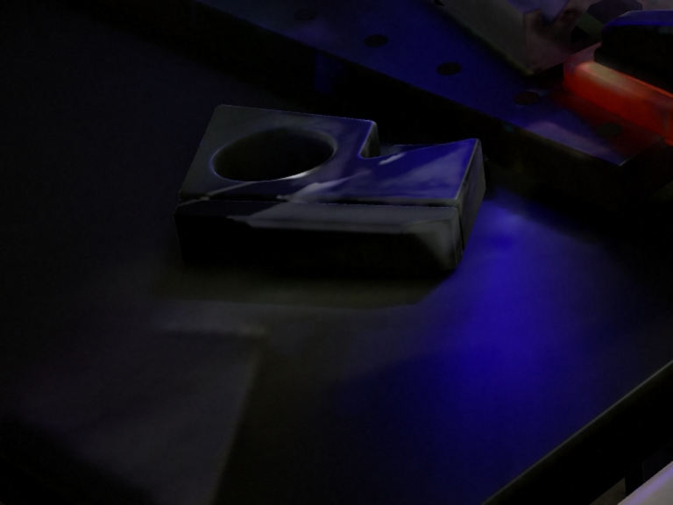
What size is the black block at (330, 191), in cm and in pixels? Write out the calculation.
Real size ≈ 6.7 cm
Edge pixels: (183, 182), (481, 202)
Size in the image = √((481 − 183)² + (202 − 182)²) = 299 px
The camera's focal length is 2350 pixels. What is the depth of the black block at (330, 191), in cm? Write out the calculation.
Depth = focal length × real size ÷ size in the image = 2350 × 6.7 ÷ 299 = 52.7 cm
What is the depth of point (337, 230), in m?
0.51
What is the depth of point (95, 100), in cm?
59.5
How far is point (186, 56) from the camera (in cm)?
60.9
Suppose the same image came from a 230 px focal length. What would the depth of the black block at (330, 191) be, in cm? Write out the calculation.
Depth = focal length × real size ÷ size in the image = 230 × 6.7 ÷ 299 = 5.2 cm
